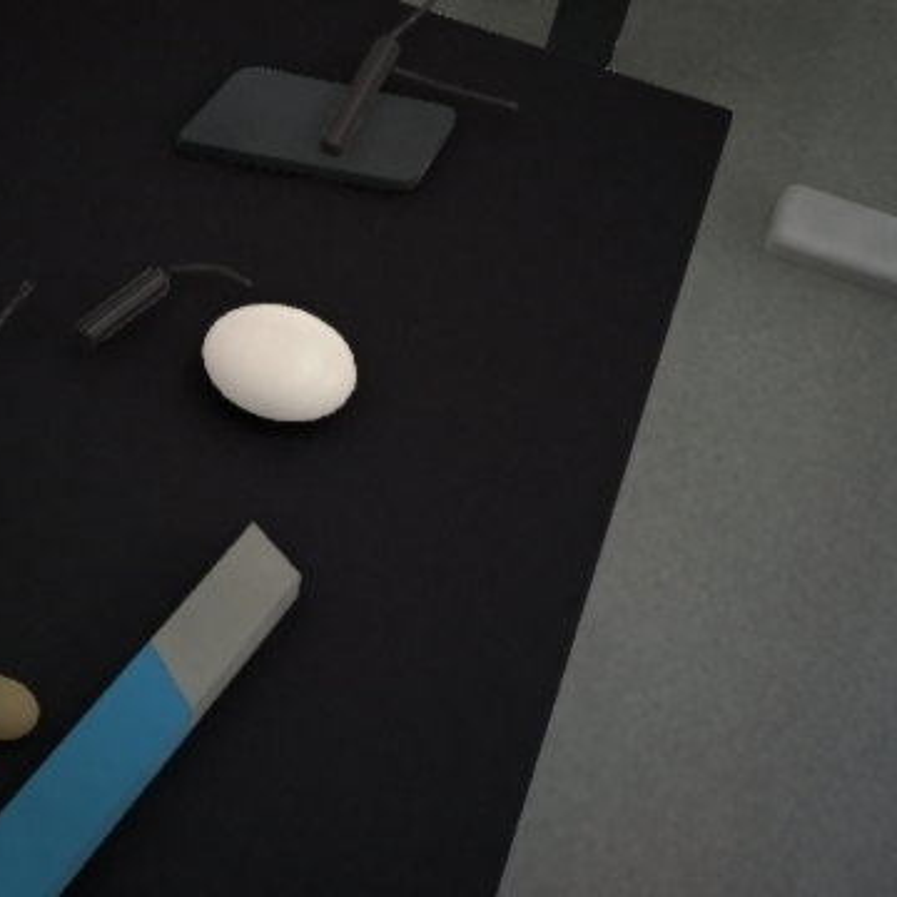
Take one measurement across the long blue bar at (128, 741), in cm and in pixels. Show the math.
True span ≈ 2.9 cm
Endpoints: (89, 708), (159, 768)
Span in pixels = √((159 − 89)² + (768 − 708)²) = 92 px
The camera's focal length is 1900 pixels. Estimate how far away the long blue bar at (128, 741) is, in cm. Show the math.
Distance = focal length × true span / span in pixels = 1900 × 2.9 / 92 = 59.9 cm
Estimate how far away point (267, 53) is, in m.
0.768
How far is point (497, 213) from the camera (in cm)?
73.8
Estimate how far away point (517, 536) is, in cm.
66.4
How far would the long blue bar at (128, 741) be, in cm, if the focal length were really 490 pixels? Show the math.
Distance = focal length × true span / span in pixels = 490 × 2.9 / 92 = 15.4 cm
